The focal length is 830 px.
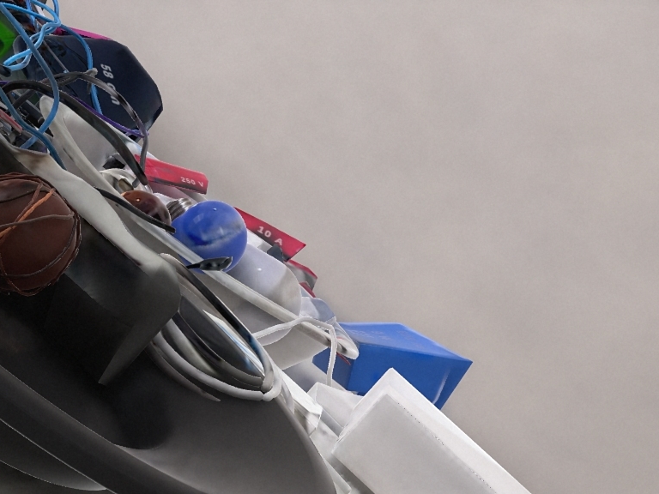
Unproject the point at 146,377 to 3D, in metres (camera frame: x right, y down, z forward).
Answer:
(-0.074, 0.053, 0.333)

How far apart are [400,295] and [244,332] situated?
54.9cm

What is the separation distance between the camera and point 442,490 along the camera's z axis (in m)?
0.40

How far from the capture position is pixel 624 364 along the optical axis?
86.4cm

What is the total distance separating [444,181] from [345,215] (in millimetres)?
119

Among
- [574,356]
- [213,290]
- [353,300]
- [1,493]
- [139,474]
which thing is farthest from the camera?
[353,300]

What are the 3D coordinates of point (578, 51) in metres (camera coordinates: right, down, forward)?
(0.279, -0.218, 0.932)

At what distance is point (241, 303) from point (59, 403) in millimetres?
247

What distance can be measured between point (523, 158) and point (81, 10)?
606 millimetres

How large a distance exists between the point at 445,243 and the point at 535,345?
0.478 ft

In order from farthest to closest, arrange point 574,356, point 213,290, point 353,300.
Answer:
point 353,300 → point 574,356 → point 213,290

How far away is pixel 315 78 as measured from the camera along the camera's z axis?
0.99 metres

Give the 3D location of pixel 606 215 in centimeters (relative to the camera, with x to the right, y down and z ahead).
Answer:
(29.7, -3.4, 89.5)

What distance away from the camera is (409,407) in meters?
0.43

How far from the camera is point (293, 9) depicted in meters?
1.02

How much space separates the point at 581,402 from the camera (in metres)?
0.87

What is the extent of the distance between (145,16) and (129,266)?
0.82 m

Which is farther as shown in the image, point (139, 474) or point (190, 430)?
point (190, 430)

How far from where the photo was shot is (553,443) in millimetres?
866

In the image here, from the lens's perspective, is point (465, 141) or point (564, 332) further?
point (465, 141)

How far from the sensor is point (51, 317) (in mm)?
322

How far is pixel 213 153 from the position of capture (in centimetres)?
100.7

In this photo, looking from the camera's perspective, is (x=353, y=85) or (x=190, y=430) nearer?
(x=190, y=430)
